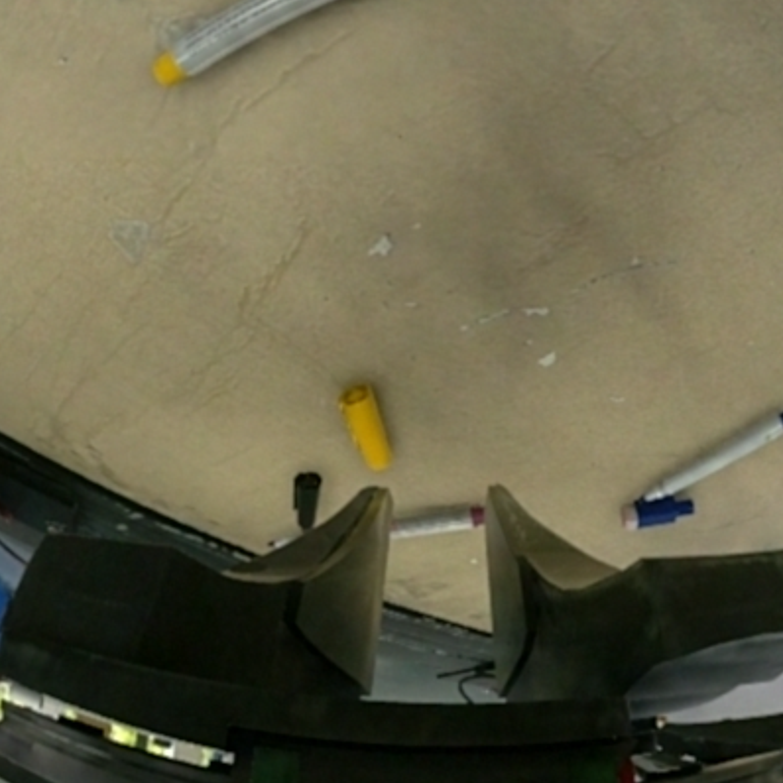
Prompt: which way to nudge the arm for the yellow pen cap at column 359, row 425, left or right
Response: Should be left.

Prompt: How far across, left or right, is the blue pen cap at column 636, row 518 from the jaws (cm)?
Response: Estimate: 10.4 centimetres to the right.

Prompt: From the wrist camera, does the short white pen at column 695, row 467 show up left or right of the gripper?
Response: Right, I think.

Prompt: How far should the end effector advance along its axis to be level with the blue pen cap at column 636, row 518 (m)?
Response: Approximately 0.035 metres.

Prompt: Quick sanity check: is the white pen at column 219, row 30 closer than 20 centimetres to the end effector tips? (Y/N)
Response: Y

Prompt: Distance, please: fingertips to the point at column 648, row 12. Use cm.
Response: Distance is 14.6 centimetres.

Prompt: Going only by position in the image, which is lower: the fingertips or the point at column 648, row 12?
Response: In the image, the fingertips appear lower than the point at column 648, row 12.

